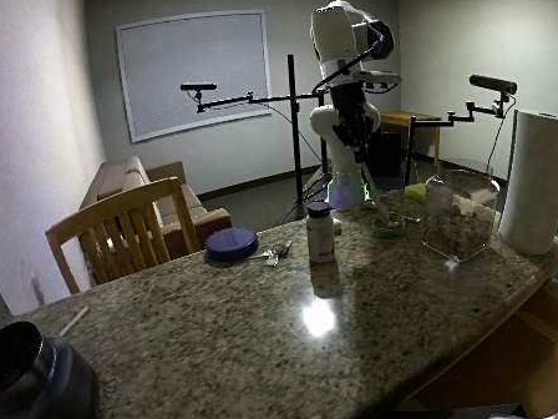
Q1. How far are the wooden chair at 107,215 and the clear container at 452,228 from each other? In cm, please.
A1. 94

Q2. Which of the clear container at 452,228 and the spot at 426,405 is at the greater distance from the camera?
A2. clear container at 452,228

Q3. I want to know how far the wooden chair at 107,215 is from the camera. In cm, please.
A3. 93

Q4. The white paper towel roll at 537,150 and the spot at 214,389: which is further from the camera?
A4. white paper towel roll at 537,150

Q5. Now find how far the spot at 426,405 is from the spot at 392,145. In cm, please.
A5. 157

